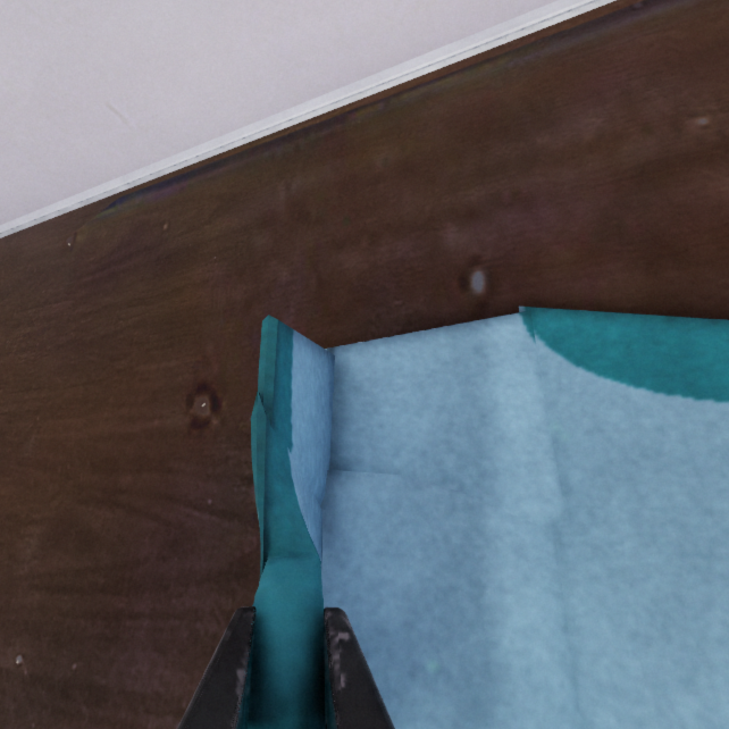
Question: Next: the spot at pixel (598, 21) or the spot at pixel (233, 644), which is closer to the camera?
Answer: spot at pixel (233, 644)

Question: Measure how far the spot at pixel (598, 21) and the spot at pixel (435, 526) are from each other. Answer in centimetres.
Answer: 23.6

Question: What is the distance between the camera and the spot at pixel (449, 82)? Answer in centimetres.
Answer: 27.2

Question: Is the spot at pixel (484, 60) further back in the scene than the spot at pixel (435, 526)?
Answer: Yes

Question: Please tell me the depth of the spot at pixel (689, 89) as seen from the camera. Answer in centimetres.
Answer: 21.7

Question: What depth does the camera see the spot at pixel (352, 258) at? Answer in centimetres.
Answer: 25.3

